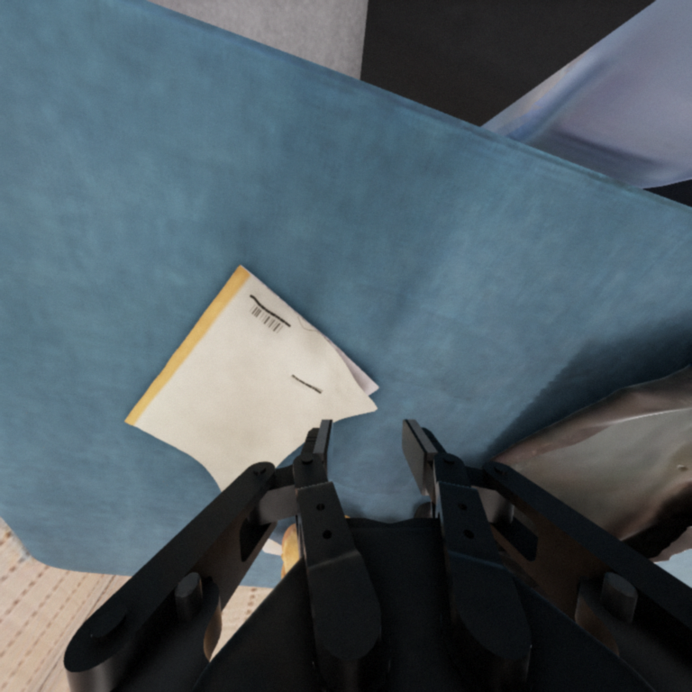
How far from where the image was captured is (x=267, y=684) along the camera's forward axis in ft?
0.129

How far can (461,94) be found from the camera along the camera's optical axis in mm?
213

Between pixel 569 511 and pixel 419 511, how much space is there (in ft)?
0.923

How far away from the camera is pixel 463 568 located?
5.0cm

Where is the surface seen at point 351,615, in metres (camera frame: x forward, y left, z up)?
(0.042, -0.001, -0.050)

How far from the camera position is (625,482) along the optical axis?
11.07 inches

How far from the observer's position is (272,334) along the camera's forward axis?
18.2 cm

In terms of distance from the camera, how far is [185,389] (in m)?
0.208

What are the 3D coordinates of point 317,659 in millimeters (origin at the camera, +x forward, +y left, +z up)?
(41, 5, -57)

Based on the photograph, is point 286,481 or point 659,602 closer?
point 659,602

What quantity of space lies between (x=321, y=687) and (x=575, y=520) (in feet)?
0.264

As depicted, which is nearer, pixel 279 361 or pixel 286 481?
pixel 286 481

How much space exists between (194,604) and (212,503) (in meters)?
0.026

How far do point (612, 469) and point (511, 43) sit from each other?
16.56 inches

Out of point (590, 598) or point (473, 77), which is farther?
point (473, 77)

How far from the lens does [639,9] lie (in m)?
0.115

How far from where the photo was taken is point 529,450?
0.219m
